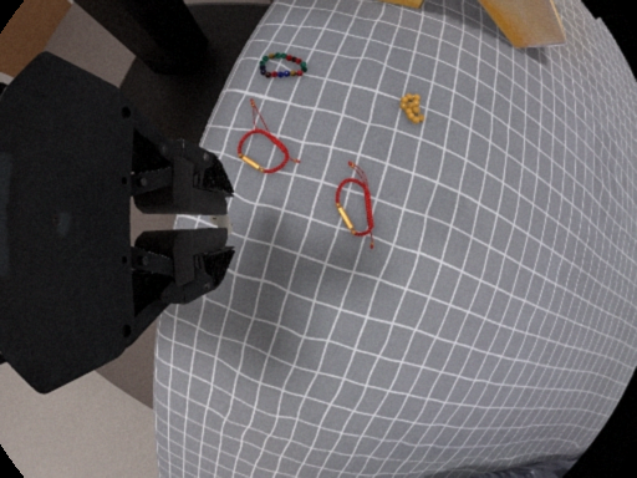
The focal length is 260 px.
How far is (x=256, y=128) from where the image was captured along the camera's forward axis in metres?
0.34

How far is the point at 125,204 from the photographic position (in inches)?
2.52

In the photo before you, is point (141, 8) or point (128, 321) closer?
point (128, 321)

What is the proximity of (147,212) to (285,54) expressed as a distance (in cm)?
33.8

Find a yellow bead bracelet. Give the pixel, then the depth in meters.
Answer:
(411, 105), 0.319 meters

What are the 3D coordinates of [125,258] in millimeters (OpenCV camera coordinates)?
(-60, 6, 65)

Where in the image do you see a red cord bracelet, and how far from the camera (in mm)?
(261, 169), 337 mm

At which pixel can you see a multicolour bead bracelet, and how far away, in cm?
(263, 67), 32.6 cm

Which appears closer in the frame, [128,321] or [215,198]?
[128,321]

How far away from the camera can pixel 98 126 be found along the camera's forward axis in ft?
0.16

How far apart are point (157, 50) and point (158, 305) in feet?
2.45

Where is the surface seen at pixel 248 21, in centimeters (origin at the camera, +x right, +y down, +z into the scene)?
(-22.7, -70.1, 61.7)

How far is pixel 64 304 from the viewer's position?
0.04 meters

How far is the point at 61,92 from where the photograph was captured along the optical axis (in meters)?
0.03

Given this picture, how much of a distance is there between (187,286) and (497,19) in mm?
579

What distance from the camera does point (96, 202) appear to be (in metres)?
0.05

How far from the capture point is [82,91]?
1.56 inches

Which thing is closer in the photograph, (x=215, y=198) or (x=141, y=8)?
(x=215, y=198)

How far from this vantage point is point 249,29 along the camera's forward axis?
0.62 metres

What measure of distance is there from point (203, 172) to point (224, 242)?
0.06m
